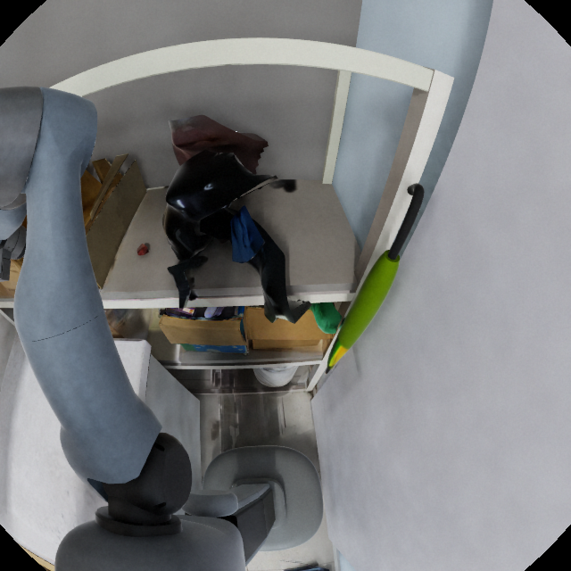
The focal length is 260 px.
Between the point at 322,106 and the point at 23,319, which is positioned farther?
the point at 322,106

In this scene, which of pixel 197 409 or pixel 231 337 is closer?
pixel 231 337

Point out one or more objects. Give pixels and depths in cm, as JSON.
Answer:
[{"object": "blue cloth", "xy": [246, 228], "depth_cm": 57.8}, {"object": "green yellow umbrella", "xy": [361, 304], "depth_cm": 52.5}]

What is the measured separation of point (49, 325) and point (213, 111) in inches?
32.66

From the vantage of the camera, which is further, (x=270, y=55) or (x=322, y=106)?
(x=322, y=106)

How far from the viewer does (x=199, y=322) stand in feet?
2.417

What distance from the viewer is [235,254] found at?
601 millimetres

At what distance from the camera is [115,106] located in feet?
1.931

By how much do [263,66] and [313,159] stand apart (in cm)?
39.4

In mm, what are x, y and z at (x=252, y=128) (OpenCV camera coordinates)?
(-111, -536, 761)

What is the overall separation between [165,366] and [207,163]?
32.86 inches

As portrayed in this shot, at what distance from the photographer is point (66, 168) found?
0.125 meters

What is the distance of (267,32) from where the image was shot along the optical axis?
0.493m

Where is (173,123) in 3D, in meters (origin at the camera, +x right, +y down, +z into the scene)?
(-0.309, -0.447, 0.563)

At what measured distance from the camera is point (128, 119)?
63.9 cm

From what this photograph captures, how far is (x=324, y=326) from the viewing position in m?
0.684

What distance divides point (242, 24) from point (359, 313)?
877 mm

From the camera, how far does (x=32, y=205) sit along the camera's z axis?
0.386 feet
